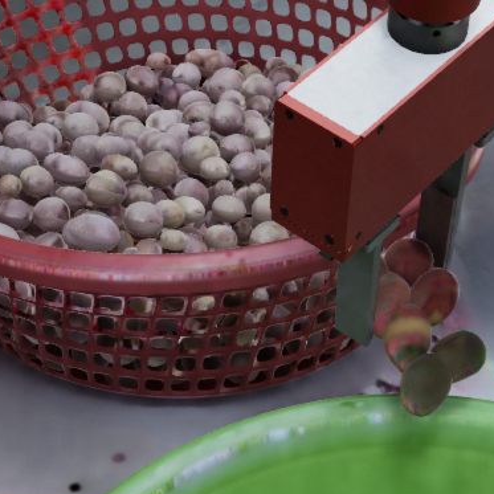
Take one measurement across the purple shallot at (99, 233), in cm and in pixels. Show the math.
Real size ≈ 3.1 cm
Edges: (66, 230), (120, 235)
Apparent size = √((120 - 66)² + (235 - 230)²) = 54 px
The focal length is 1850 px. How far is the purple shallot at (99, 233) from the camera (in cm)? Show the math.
Distance = focal length · real size / apparent size = 1850 · 3.1 / 54 = 106.2 cm
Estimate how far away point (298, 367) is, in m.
1.137
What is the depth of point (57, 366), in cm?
110.7
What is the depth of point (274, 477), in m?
0.942
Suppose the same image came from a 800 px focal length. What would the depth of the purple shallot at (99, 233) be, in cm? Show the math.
Distance = focal length · real size / apparent size = 800 · 3.1 / 54 = 45.9 cm
